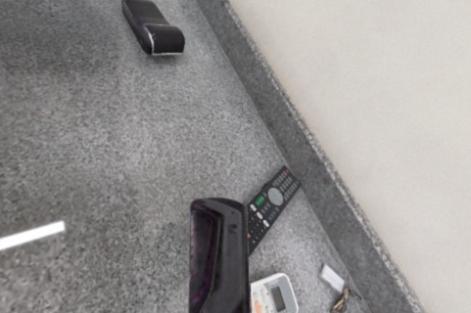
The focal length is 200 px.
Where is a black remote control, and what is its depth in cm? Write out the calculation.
Pixel: (275, 189)
Edge pixels: (250, 199), (277, 218)
Size in the image = sqrt((277 - 250)**2 + (218 - 199)**2) = 33 px
Real size ~ 5.4 cm
Depth = focal length * real size / size in the image = 200 * 5.4 / 33 = 32.7 cm
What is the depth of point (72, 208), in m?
0.25
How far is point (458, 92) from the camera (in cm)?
23.7
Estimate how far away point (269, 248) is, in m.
0.33
